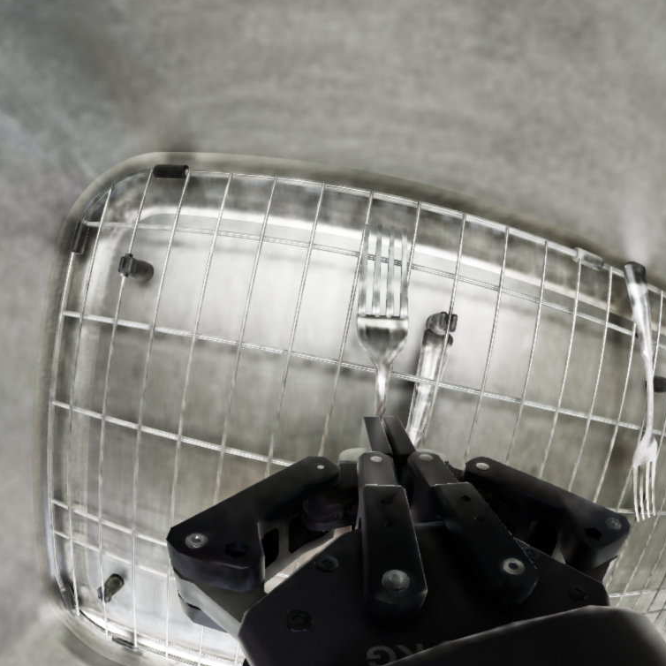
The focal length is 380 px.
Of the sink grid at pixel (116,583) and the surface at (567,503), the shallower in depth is the surface at (567,503).
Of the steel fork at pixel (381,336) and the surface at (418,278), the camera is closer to the steel fork at pixel (381,336).
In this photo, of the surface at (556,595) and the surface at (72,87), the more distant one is the surface at (72,87).
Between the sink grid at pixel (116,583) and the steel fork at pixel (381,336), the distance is 0.262 m.
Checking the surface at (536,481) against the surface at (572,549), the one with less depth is the surface at (572,549).
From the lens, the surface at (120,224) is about 0.205 m away.
